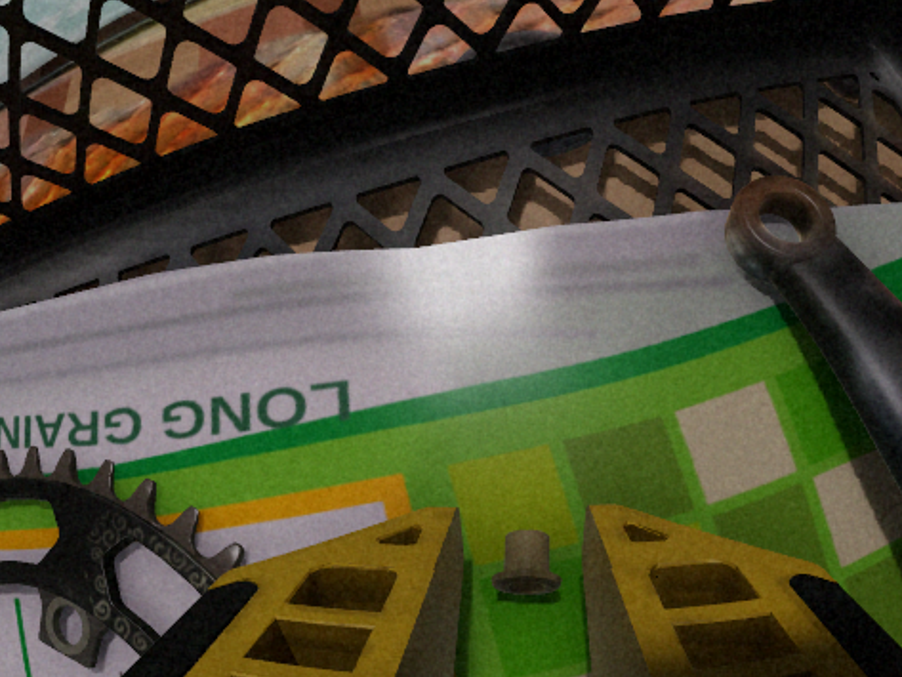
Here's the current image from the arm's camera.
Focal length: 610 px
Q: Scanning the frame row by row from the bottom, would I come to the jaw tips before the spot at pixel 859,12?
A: Yes.
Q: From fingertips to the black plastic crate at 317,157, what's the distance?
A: 10.2 centimetres.
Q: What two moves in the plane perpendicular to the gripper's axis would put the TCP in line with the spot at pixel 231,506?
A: Left 5.7 centimetres and down 1.2 centimetres.
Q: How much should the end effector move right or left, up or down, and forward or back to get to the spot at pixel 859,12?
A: Right 10.1 centimetres, up 8.5 centimetres and forward 10.7 centimetres.
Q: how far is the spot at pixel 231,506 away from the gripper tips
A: 5.9 centimetres.
